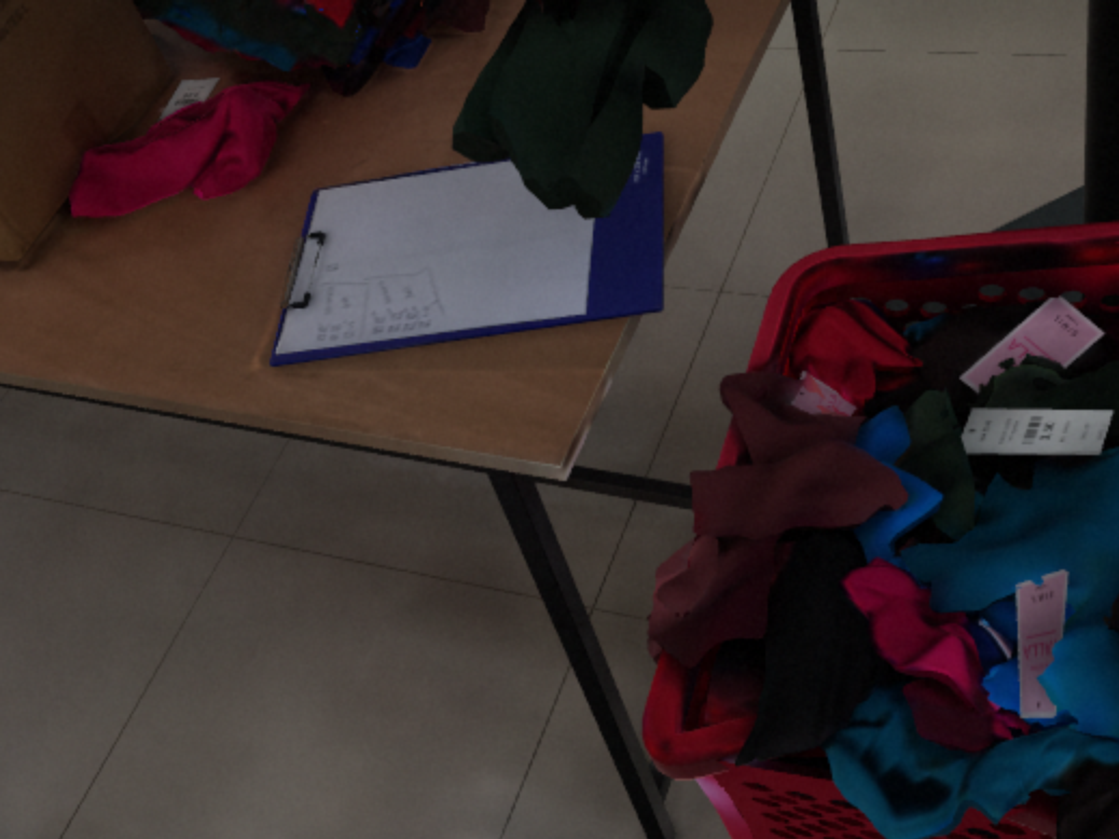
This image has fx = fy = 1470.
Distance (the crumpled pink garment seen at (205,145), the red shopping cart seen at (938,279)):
30 inches
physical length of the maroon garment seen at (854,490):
5 inches
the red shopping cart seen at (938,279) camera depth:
43 inches
